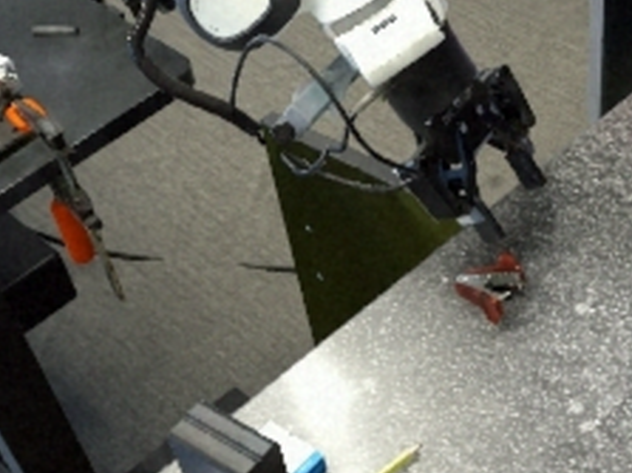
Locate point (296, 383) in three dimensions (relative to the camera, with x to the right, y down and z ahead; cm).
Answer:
(-1.5, 11.5, 104.5)

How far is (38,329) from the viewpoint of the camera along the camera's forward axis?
2.31m

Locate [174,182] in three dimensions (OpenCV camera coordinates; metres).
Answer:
(-0.257, -0.097, 2.508)

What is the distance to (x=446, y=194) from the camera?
1.04 meters

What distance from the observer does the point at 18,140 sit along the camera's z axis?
1.43m

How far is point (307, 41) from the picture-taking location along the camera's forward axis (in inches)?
107.90

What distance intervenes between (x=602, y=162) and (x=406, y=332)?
249 millimetres

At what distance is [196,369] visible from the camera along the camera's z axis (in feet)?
7.20

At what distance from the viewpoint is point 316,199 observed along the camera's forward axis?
1.35 meters

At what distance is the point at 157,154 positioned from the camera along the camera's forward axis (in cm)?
256.8

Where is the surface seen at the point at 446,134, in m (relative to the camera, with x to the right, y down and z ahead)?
(0.103, -0.080, 1.054)

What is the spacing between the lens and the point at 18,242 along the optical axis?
6.604ft

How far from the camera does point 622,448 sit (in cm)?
95.6
